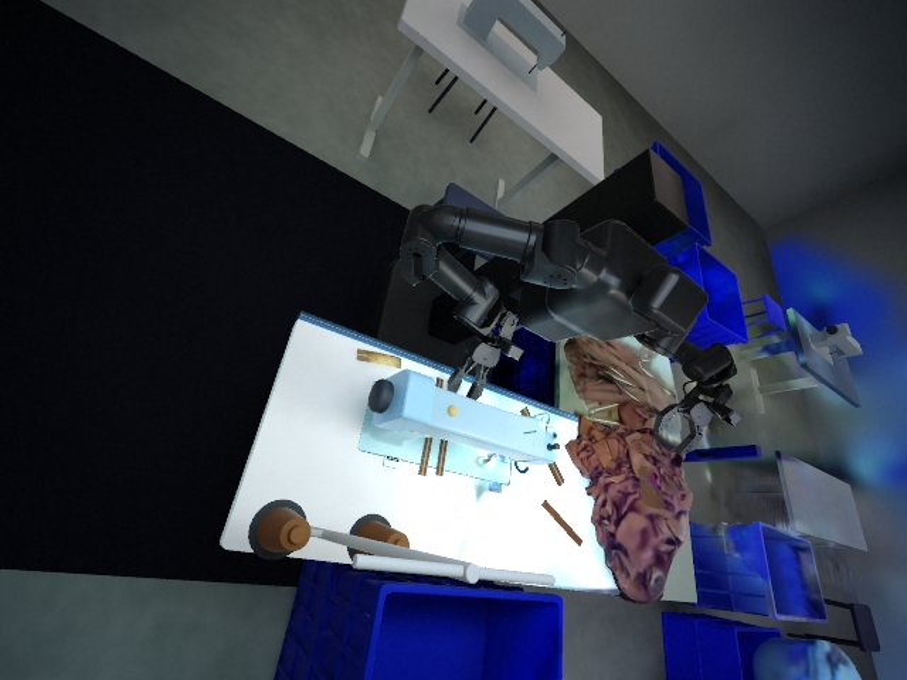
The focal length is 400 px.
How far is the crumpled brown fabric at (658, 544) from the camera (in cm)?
131.3
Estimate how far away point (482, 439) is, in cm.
91.7
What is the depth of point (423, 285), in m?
1.773
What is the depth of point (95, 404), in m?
1.288
